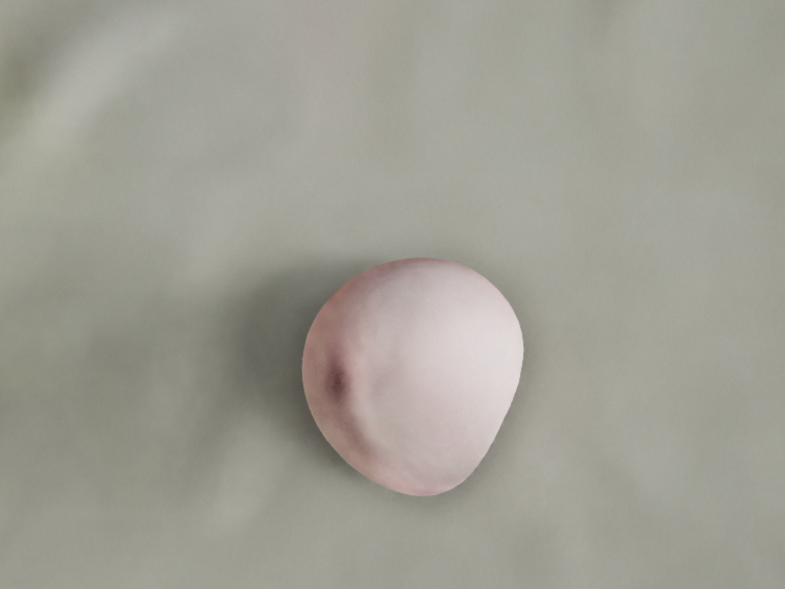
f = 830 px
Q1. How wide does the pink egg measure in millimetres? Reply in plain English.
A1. roughly 61 mm

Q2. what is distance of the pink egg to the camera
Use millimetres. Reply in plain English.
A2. It's 222 mm away.

